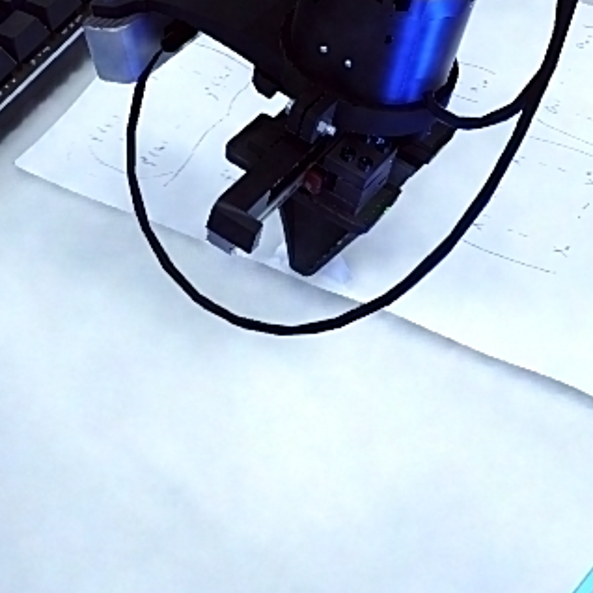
Estimate the camera's range to the point at x=502, y=193. Measure in inches. Approximately 20.3 in.
What is the distance between the camera and the point at x=137, y=241 (inches)? Approximately 20.6 in.
What's the spatial distance between the point at x=502, y=193 and the point at x=502, y=317 (inches)? Approximately 2.8 in.
